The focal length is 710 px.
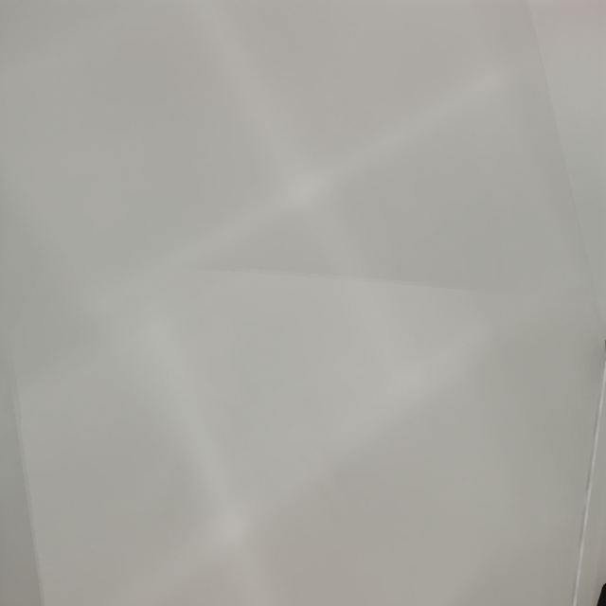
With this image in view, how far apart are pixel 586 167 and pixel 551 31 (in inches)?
0.77

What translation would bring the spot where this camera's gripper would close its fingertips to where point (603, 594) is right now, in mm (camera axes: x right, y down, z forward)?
(50, -1, 0)

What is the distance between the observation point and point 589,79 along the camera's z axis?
0.10 meters

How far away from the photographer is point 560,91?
3.93 inches

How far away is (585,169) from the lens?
0.10m

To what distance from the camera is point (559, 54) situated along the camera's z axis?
3.91 inches

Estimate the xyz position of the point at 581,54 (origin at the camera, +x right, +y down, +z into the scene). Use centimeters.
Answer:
(3.9, -3.5, 9.9)

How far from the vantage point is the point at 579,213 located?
101 millimetres

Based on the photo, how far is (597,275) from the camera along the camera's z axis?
10.2 centimetres

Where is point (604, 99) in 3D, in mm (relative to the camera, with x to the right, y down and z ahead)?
(43, -29, 100)

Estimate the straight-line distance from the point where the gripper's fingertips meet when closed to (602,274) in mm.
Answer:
69

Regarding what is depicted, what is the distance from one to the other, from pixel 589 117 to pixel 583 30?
12 mm

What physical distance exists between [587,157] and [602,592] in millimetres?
63

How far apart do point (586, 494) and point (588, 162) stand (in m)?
0.05

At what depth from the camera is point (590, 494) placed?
96 millimetres

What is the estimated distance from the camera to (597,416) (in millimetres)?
97

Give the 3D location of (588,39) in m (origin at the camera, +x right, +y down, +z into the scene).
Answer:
(0.040, -0.037, 0.099)

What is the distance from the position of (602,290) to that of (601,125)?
2.4cm

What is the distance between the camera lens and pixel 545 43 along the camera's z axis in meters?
0.10
